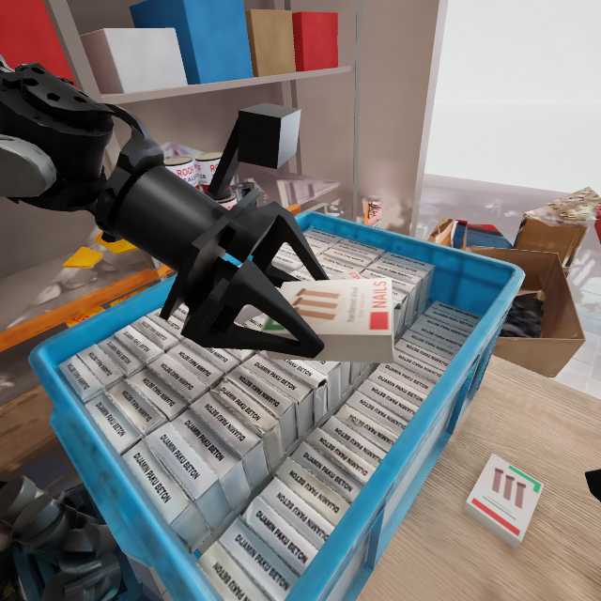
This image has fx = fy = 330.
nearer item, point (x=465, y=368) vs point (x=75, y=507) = point (x=465, y=368)
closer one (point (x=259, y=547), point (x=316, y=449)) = point (x=259, y=547)
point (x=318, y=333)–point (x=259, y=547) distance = 0.239 m
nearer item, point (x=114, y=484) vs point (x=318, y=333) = point (x=318, y=333)
